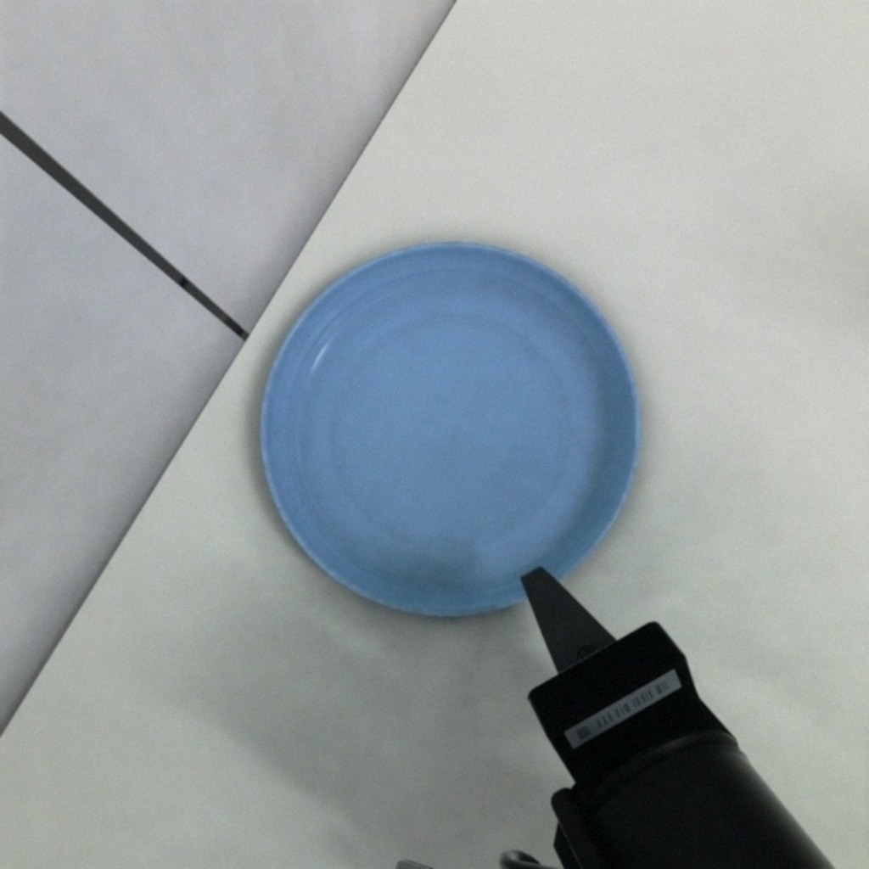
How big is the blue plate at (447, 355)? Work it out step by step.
Physical span ≈ 19.9 cm
Opposite edges: (260, 428), (640, 428)
Span in pixels = 640 - 260 = 380 px
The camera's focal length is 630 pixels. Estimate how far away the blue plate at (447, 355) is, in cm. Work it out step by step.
Depth = focal length × physical span / span in pixels = 630 × 19.9 / 380 = 33.0 cm
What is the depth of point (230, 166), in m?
0.287
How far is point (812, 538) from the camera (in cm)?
32.7
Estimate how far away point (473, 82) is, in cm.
38.8
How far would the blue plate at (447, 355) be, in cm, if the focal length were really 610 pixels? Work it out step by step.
Depth = focal length × physical span / span in pixels = 610 × 19.9 / 380 = 31.9 cm
